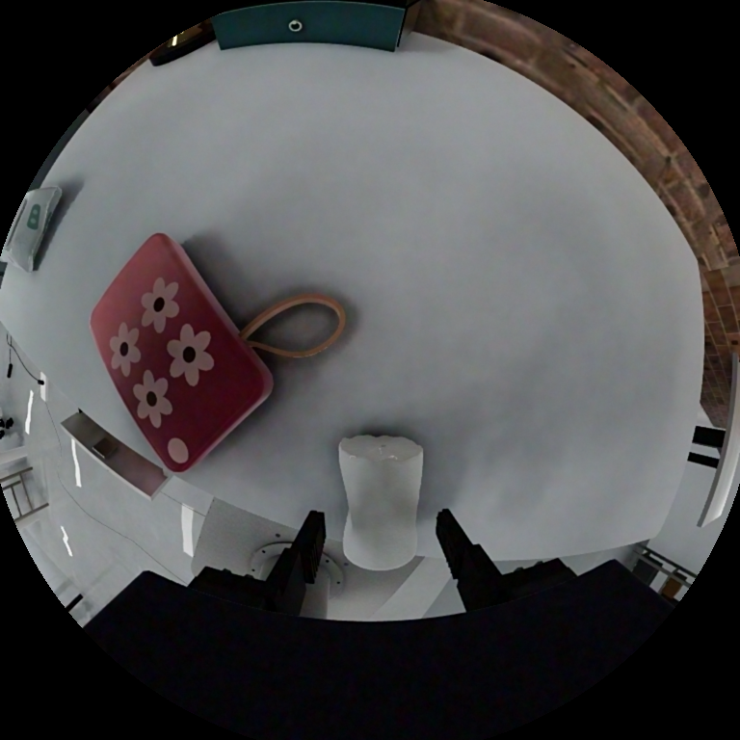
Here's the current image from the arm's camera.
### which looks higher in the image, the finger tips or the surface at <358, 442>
The surface at <358, 442>

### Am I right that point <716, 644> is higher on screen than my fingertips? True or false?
False

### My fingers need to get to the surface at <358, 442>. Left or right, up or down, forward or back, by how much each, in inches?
0.4 left, 1.6 up and 0.7 forward

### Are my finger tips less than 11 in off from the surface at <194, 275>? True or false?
True

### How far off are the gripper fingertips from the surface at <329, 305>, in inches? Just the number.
4.8

